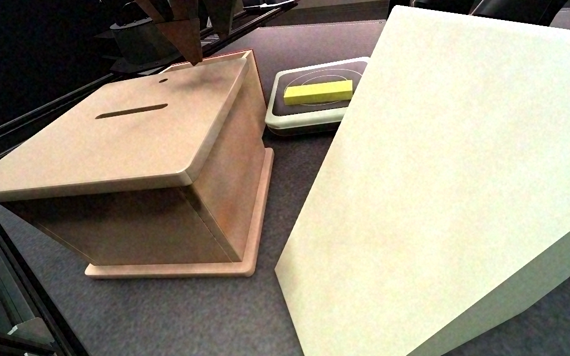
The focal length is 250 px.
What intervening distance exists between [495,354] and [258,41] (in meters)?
0.725

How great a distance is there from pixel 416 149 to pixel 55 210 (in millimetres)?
204

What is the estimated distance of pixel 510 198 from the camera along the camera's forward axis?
0.202 ft

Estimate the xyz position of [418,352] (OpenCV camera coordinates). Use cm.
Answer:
(4.9, 6.5, 9.2)

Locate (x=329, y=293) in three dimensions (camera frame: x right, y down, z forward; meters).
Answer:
(0.022, 0.058, 0.125)

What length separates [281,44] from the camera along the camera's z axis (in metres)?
0.601

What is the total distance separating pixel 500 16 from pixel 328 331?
0.141 meters

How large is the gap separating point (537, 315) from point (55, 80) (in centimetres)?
88.0

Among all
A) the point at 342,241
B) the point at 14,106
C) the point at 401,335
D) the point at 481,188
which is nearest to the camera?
the point at 481,188

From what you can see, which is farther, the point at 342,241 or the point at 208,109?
the point at 208,109

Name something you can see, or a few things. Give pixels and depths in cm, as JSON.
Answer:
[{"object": "yellow block", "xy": [343, 88], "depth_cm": 27.7}, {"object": "wooden box", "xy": [153, 173], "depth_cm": 11.6}]

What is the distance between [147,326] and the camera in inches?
6.94

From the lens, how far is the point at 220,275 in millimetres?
187

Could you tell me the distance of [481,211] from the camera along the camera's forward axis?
0.220ft

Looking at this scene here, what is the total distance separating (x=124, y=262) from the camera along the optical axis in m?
0.202

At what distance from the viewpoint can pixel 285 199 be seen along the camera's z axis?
0.777 feet

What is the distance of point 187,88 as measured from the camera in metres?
0.190

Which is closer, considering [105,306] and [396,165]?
[396,165]
